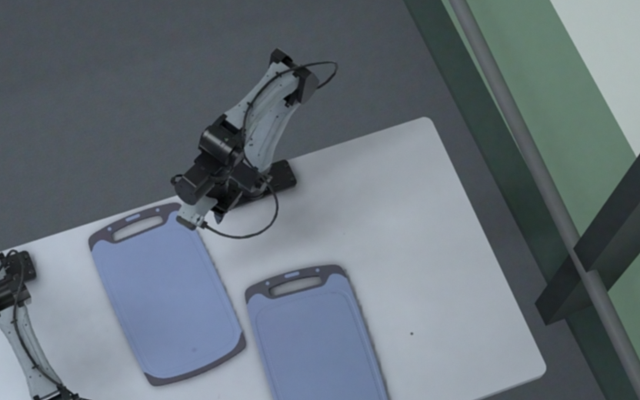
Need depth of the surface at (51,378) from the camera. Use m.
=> In camera coordinates, the surface at (51,378) has a depth of 2.57 meters.
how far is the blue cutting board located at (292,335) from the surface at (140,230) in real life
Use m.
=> The Euclidean distance from the surface at (140,230) to the blue cutting board located at (292,335) measures 0.42 meters.
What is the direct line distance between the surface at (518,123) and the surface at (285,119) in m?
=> In the real scene, the surface at (518,123) and the surface at (285,119) are separated by 0.94 meters, point to point.
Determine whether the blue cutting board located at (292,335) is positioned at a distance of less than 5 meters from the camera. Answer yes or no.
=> yes
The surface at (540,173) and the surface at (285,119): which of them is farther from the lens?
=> Between the surface at (540,173) and the surface at (285,119), the object deeper in the scene is the surface at (540,173).
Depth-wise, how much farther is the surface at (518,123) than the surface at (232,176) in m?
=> The additional distance from the camera to the surface at (518,123), beyond the surface at (232,176), is 0.63 meters.
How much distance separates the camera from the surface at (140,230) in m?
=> The surface at (140,230) sits 3.11 meters from the camera.
